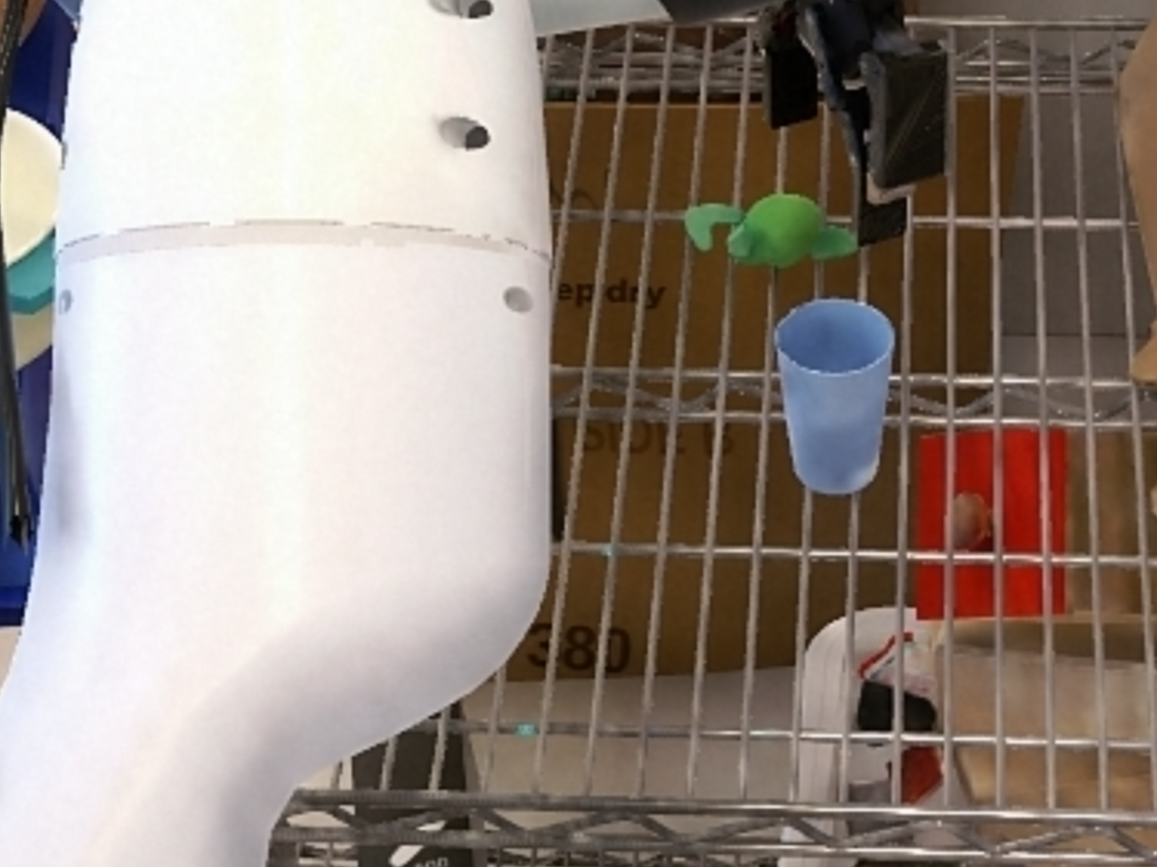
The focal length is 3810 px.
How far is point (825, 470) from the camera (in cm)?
160.8
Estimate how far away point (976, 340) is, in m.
2.431
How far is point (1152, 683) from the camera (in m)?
1.519
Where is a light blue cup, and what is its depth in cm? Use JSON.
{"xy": [822, 405], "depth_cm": 158.2}
